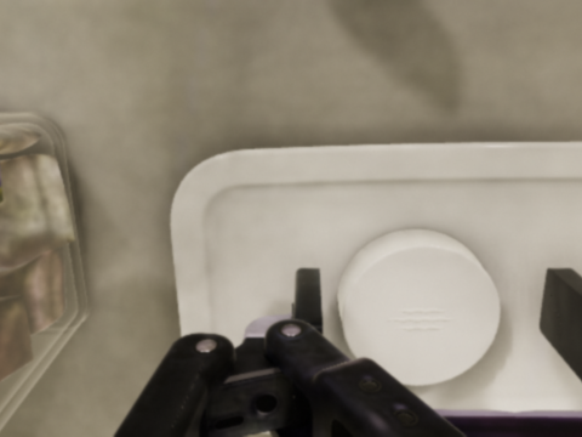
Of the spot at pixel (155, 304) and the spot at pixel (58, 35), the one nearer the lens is the spot at pixel (58, 35).
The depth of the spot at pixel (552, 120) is 18.6cm.
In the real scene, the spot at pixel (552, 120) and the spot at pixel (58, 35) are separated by 18.0cm, point to point.
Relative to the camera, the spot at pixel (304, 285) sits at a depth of 14.3cm.
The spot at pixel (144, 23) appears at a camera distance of 18.2cm.
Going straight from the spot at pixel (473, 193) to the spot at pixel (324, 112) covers 6.0cm.
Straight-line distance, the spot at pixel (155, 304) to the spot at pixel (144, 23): 10.8cm.
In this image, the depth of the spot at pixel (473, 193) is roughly 16.5cm.
